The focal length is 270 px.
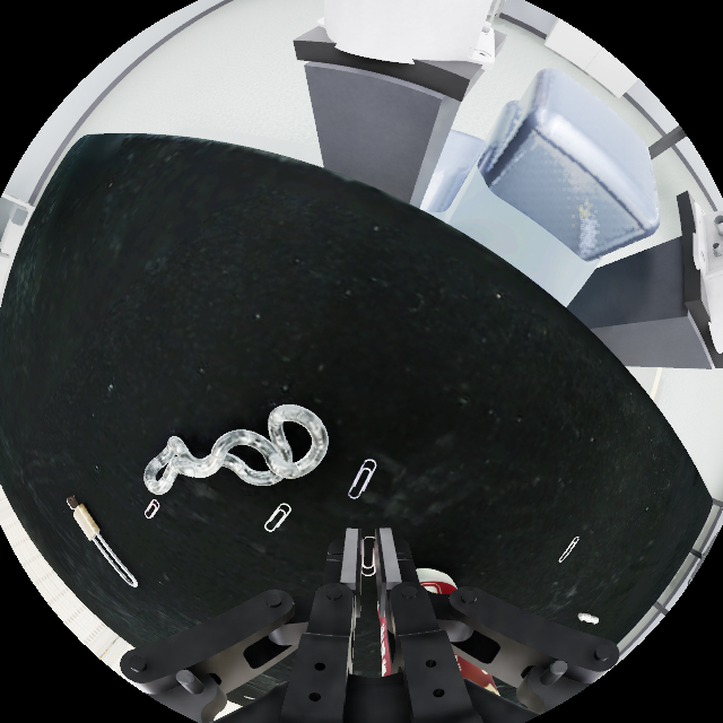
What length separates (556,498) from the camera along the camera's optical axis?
5.86 inches

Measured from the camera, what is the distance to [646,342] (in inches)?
9.96

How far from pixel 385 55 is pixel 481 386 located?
0.27 metres

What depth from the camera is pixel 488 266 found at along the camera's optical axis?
0.15 metres

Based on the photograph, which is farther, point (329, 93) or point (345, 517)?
point (329, 93)

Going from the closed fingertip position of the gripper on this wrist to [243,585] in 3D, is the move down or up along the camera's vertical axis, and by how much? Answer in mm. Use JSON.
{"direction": "down", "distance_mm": 92}

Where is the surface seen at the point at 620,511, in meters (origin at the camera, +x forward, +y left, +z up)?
(0.149, -0.251, -0.145)

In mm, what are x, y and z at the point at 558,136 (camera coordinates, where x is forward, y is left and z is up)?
(149, -191, 218)

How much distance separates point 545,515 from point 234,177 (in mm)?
332

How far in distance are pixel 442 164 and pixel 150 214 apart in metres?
0.67

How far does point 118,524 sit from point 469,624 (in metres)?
0.29

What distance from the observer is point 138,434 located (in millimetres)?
148

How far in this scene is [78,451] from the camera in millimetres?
148

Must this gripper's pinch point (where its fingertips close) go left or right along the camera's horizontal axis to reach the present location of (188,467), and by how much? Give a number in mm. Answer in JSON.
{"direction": "left", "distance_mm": 94}

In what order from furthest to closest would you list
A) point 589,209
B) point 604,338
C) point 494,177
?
point 604,338 > point 494,177 > point 589,209

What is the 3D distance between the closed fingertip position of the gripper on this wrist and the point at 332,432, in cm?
6.8

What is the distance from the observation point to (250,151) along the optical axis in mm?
146

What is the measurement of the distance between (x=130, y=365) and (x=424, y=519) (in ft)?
0.74

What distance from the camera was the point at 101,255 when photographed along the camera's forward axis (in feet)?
0.48

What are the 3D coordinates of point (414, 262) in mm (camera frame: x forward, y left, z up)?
(147, -30, 56)

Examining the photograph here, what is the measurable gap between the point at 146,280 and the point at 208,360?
0.08 m

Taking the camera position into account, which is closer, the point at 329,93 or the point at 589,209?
the point at 329,93

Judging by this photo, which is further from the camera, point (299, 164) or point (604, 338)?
point (604, 338)

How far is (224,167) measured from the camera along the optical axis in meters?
0.15

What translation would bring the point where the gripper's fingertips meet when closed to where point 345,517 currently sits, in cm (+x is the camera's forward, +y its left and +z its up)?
(4.9, 1.3, -1.2)

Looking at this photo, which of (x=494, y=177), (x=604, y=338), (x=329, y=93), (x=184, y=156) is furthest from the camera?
(x=604, y=338)

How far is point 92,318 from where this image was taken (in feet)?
0.48
